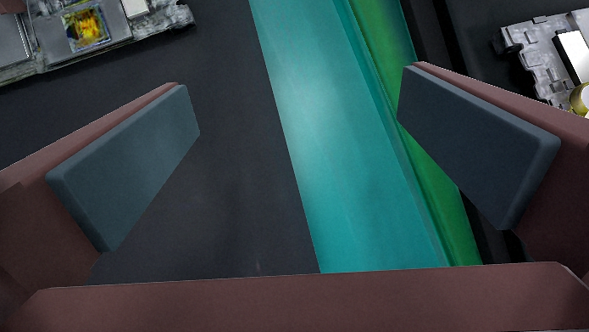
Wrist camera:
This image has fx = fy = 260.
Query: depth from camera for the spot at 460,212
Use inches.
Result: 6.2 in
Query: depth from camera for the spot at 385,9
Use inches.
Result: 7.1 in
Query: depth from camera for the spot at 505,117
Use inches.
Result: 1.9 in
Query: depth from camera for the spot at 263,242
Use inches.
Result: 6.2 in
